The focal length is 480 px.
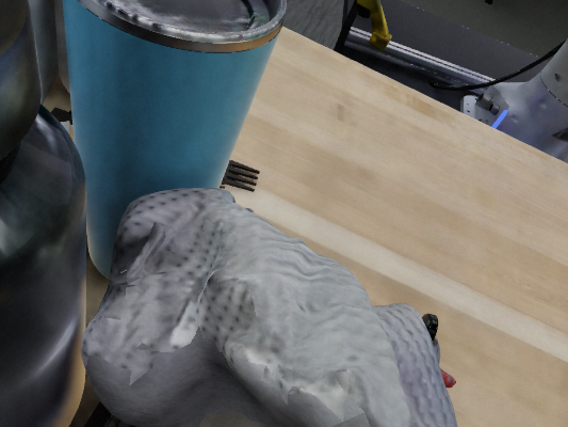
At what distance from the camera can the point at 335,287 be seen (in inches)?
6.80

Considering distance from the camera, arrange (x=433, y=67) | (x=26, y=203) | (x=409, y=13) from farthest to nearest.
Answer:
(x=409, y=13)
(x=433, y=67)
(x=26, y=203)

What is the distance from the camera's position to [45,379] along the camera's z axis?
0.546ft

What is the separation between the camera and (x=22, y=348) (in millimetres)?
138

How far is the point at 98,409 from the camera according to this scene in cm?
22.9

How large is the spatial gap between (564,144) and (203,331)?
675 mm

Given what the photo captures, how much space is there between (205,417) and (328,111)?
0.346 m

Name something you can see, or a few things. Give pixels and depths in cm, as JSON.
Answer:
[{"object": "black fork", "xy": [230, 168], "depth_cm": 38.0}]

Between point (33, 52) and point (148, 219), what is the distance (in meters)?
0.088

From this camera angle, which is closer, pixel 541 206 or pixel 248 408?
pixel 248 408

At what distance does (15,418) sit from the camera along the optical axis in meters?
0.168

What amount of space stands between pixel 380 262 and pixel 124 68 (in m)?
0.254

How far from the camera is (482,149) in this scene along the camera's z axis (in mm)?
517

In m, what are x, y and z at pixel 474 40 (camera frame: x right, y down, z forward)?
(0.420, -0.381, 1.056)

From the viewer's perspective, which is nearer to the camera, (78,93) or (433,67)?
(78,93)

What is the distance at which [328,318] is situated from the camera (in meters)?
0.156

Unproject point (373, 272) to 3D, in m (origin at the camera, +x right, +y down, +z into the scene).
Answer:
(0.067, 0.045, 0.361)

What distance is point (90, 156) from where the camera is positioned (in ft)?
0.721
